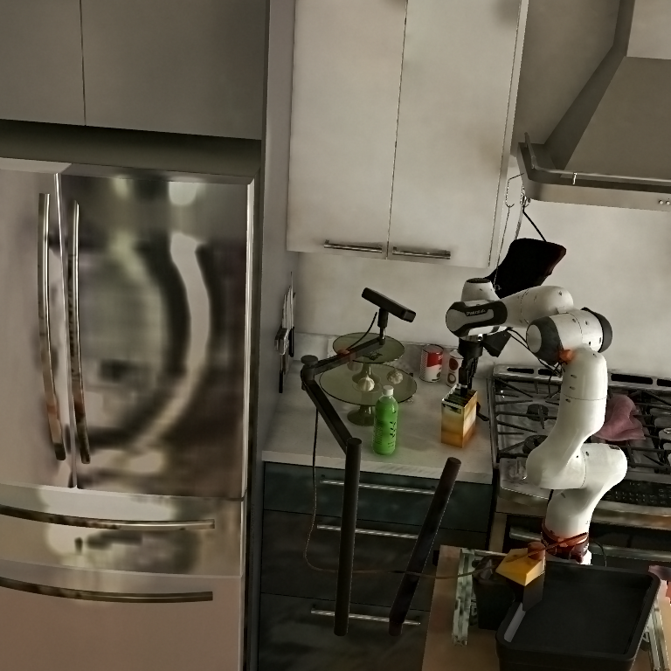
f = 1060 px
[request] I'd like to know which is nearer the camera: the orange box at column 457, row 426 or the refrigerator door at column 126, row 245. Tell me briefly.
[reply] Closer: the refrigerator door
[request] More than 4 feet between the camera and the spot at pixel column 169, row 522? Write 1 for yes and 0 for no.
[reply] 1
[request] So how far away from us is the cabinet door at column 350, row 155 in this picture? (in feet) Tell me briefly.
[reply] Around 9.9 feet.
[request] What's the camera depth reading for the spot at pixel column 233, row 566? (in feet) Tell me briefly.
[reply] I'd say 9.7 feet.
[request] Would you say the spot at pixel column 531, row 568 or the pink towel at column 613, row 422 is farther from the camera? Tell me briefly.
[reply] The pink towel at column 613, row 422, I'd say.
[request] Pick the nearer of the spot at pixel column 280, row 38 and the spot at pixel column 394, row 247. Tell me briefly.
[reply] Closer: the spot at pixel column 280, row 38
